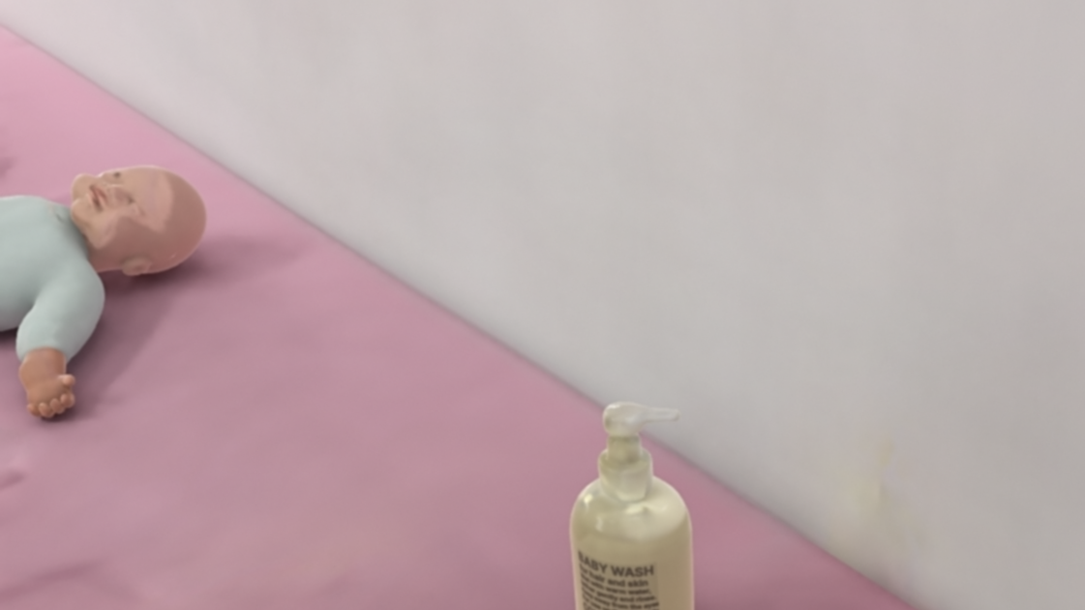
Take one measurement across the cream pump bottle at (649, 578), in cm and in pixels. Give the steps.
Physical span ≈ 7.0 cm
Edges: (573, 582), (692, 577)
Span in pixels = sqrt((692 - 573)^2 + (582 - 577)^2) = 119 px
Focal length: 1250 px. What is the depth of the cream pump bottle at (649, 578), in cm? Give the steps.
Distance = focal length * physical span / span in pixels = 1250 * 7.0 / 119 = 73.5 cm
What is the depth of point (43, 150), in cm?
151.4
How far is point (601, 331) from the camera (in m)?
0.992
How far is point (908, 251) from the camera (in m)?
0.723
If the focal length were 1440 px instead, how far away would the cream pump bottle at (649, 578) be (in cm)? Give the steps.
Distance = focal length * physical span / span in pixels = 1440 * 7.0 / 119 = 84.7 cm
